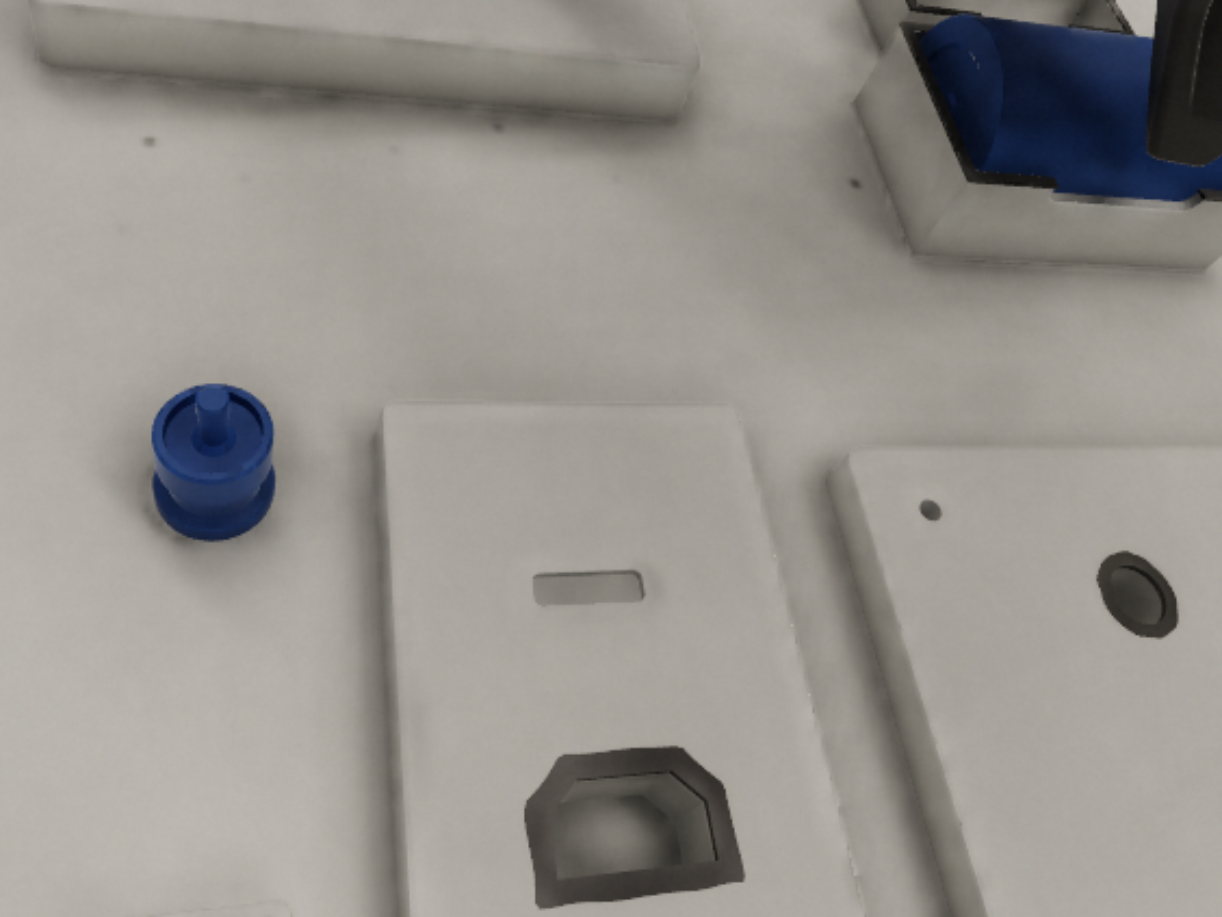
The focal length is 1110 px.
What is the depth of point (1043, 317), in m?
0.197
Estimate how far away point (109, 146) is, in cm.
16.6
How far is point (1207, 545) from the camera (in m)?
0.166
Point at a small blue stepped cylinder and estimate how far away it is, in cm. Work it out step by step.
Pixel: (198, 425)
Endpoints: (153, 462), (273, 462)
Span in pixels = 273 - 153 = 120 px
Physical span ≈ 1.3 cm
Depth = focal length · physical span / span in pixels = 1110 · 1.3 / 120 = 12.0 cm
